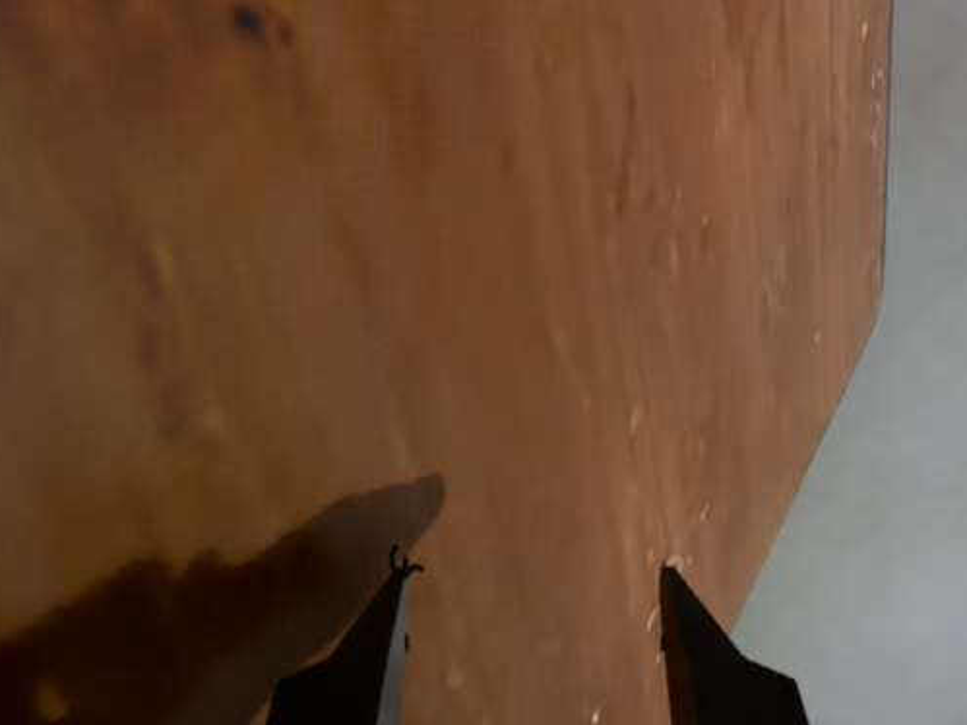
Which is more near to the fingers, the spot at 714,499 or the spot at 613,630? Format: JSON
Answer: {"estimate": "spot at 613,630"}
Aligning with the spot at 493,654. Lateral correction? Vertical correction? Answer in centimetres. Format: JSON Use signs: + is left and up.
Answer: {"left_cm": 0.6, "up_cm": -4.0}
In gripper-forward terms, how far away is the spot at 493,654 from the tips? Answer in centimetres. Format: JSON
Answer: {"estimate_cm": 3.1}
